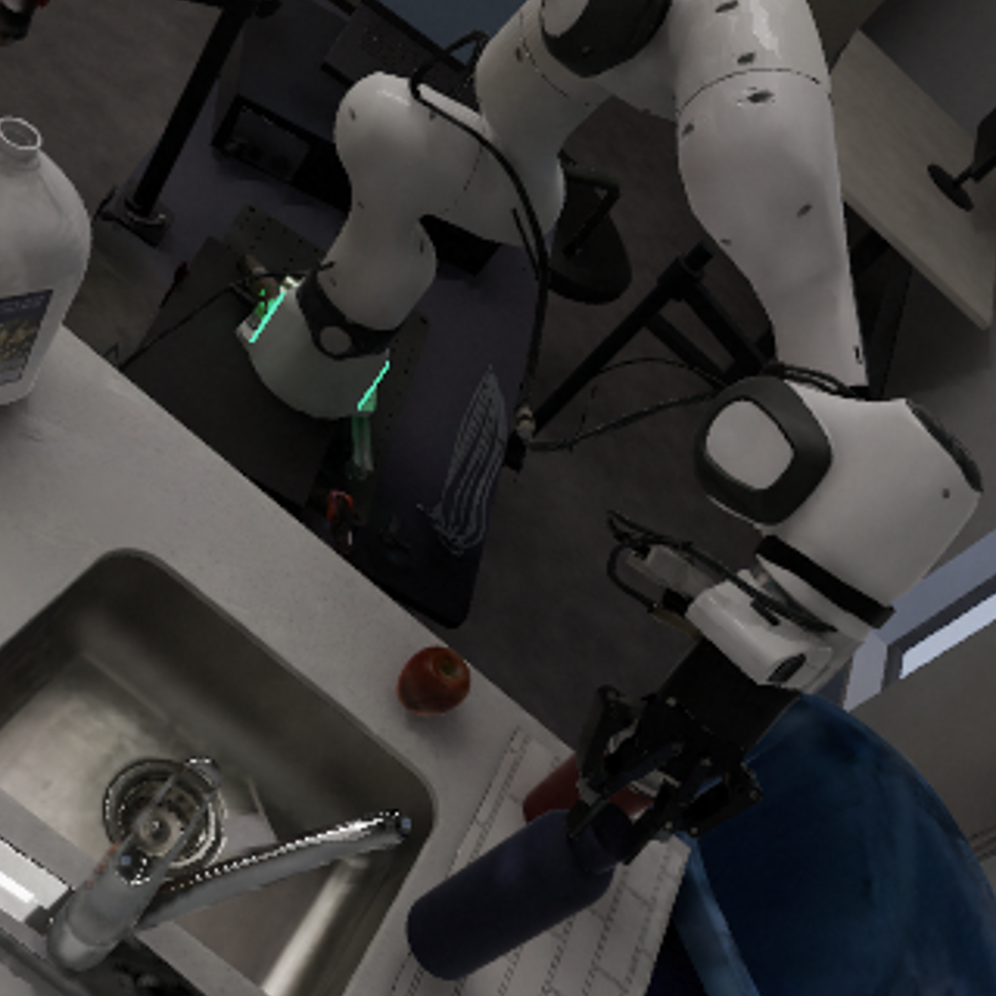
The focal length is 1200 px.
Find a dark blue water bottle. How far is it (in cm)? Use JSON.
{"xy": [499, 885], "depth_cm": 86.3}
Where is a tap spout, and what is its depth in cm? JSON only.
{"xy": [266, 860], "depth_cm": 83.8}
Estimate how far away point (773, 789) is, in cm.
168.4
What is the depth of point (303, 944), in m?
1.110
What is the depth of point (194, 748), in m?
1.164
